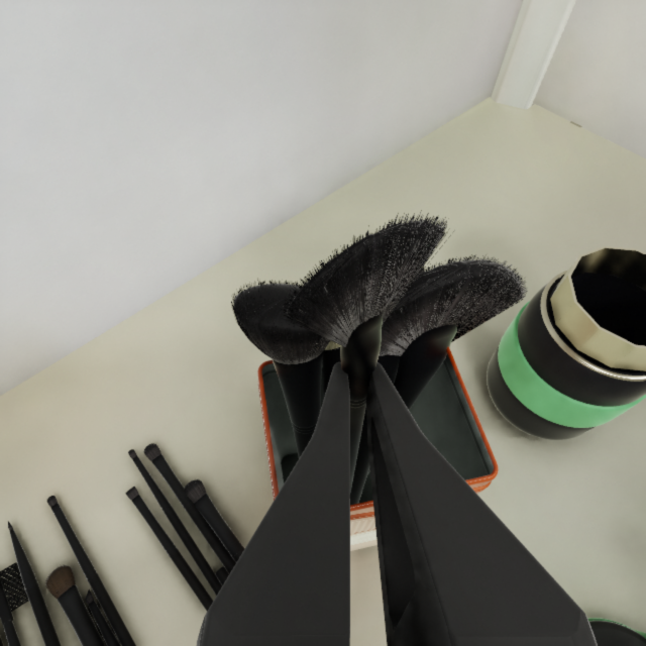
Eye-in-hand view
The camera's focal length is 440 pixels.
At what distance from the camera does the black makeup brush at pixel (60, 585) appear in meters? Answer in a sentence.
The estimated depth of the black makeup brush at pixel (60, 585) from the camera is 0.250 m.
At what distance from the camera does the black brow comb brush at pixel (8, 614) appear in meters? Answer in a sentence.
The estimated depth of the black brow comb brush at pixel (8, 614) from the camera is 0.245 m.
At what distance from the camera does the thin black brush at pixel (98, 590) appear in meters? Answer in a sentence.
The estimated depth of the thin black brush at pixel (98, 590) from the camera is 0.250 m.
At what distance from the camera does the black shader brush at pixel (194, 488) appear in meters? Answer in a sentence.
The estimated depth of the black shader brush at pixel (194, 488) from the camera is 0.280 m.
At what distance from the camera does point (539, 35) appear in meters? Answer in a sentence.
The estimated depth of point (539, 35) from the camera is 0.466 m.
